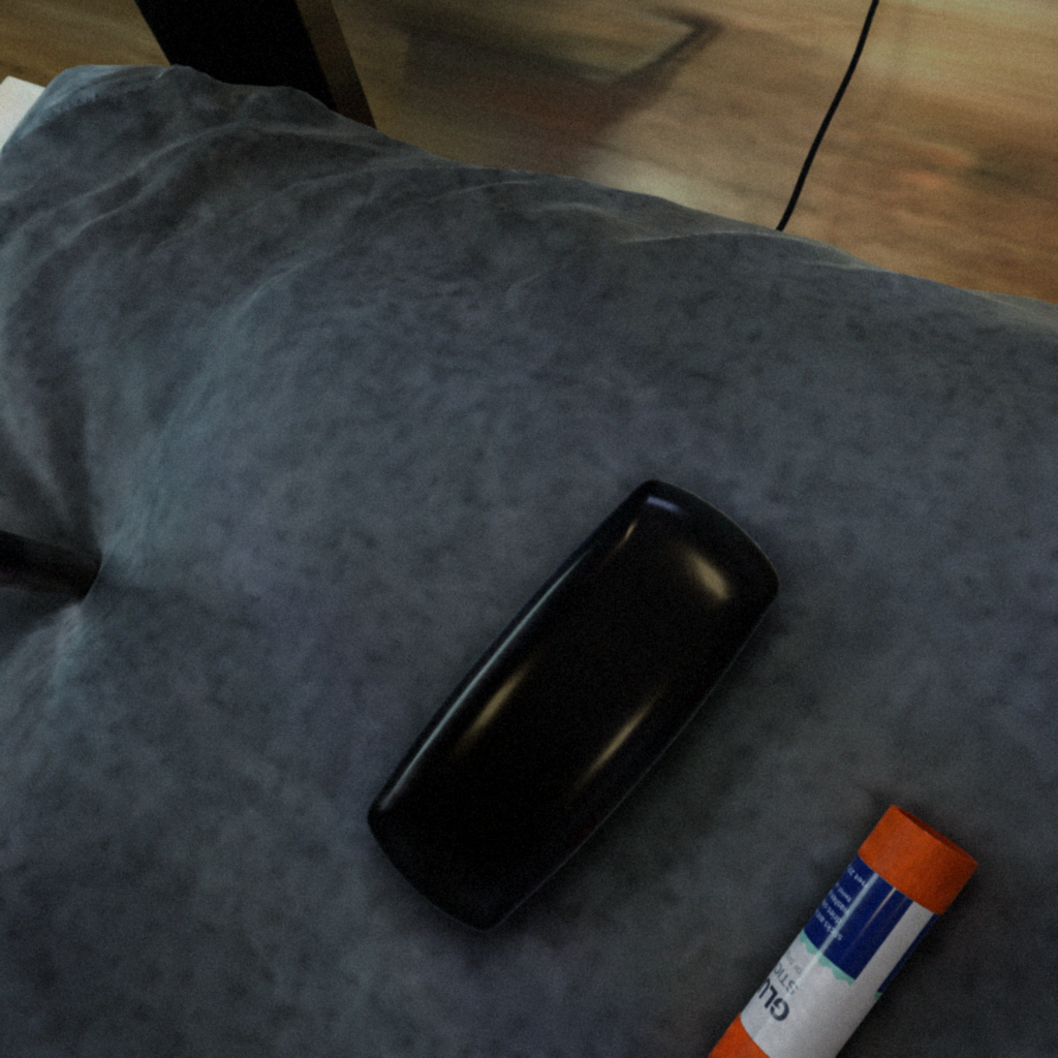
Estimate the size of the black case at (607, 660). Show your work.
True size ≈ 15.7 cm
Edges: (414, 889), (730, 517)
Size in pixels = √((730 − 414)² + (889 − 517)²) = 488 px
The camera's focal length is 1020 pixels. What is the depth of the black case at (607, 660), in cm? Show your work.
Depth = focal length × true size / size in pixels = 1020 × 15.7 / 488 = 32.8 cm
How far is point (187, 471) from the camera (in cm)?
42.3
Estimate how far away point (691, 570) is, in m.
0.323
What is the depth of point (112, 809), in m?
0.370
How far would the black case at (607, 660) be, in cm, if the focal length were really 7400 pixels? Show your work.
Depth = focal length × true size / size in pixels = 7400 × 15.7 / 488 = 238.1 cm
